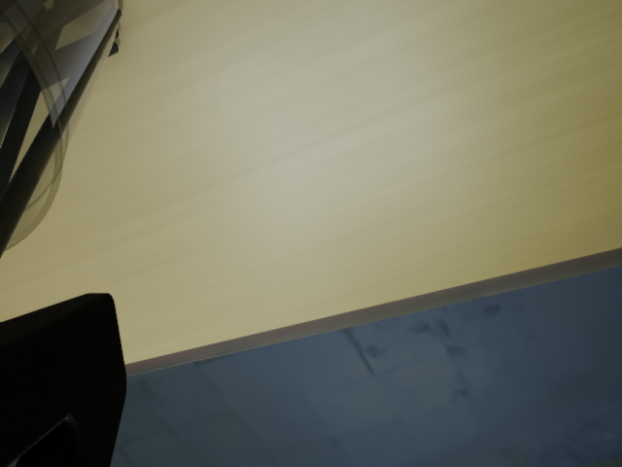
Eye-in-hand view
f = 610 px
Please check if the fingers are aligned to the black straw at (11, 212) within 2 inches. No
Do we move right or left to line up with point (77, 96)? left
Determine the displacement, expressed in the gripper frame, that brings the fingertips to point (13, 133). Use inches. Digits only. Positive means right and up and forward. -4.4, -0.7, 5.7
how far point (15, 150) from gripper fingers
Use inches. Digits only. 7.1
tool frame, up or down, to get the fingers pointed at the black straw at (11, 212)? down
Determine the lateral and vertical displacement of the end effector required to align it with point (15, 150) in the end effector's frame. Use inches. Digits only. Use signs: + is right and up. -4.3, -0.9
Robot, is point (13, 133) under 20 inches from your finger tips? Yes
